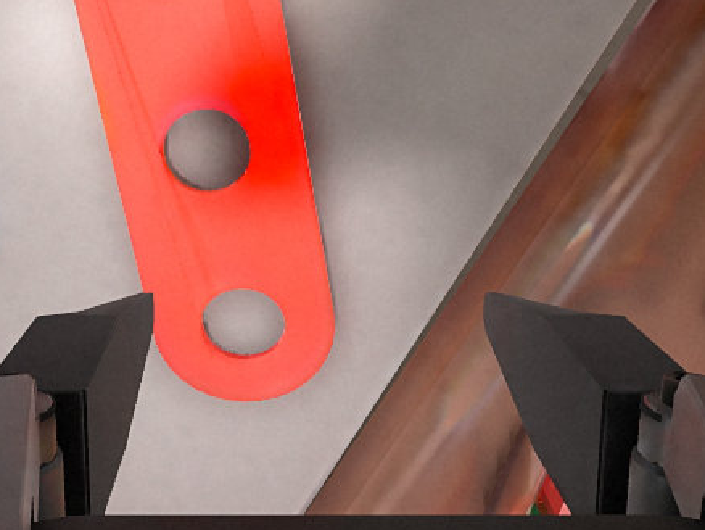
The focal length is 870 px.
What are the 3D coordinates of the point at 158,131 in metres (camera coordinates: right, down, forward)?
(-0.050, -0.034, 0.219)

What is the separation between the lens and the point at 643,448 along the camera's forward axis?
0.332 feet

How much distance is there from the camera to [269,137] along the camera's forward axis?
0.22 meters

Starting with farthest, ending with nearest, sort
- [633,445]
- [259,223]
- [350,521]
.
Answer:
[259,223] → [633,445] → [350,521]

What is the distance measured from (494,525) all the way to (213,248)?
16.9cm

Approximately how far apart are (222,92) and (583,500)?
140 mm

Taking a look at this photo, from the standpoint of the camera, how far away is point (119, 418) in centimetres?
12.4

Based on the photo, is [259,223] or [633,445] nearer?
[633,445]

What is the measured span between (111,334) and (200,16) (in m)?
0.12

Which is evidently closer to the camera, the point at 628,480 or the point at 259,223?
the point at 628,480

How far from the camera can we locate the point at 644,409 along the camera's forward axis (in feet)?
0.33

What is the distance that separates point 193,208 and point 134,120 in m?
0.03

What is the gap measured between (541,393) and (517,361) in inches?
0.51

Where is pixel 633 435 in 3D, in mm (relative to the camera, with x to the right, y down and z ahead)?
(32, 20, 107)

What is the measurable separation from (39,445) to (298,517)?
35 mm

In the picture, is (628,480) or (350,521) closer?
(350,521)

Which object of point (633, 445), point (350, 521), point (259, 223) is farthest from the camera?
point (259, 223)

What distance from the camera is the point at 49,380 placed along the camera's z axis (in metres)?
0.10

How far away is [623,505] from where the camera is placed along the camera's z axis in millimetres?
109

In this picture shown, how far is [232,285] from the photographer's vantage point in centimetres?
23.8

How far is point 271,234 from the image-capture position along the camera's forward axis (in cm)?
23.2

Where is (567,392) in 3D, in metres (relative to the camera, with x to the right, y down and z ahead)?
(0.028, 0.016, 0.119)

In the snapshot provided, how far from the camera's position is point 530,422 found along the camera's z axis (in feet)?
0.45
